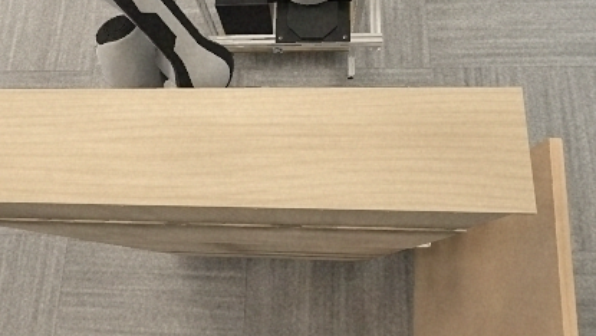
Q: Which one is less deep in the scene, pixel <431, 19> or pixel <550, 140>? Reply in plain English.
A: It's pixel <550, 140>.
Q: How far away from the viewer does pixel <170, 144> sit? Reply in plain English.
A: 421 millimeters, roughly.
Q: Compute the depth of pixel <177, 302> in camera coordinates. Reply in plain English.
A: I'd say 1466 millimeters.
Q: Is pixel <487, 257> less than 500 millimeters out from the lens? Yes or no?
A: no
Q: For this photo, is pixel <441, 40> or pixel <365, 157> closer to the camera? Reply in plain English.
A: Pixel <365, 157> is closer.
